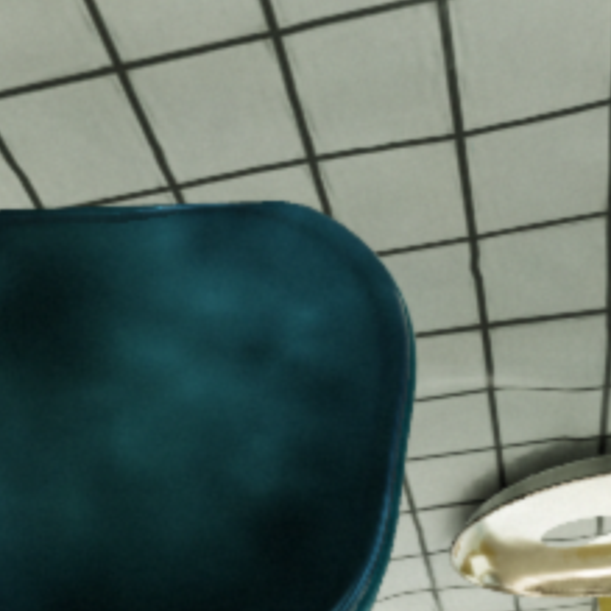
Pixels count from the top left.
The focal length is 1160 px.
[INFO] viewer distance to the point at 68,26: 26 cm.
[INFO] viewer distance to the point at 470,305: 37 cm.
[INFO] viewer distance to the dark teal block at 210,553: 9 cm.
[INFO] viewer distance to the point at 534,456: 47 cm.
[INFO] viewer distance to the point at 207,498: 9 cm.
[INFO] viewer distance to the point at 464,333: 38 cm.
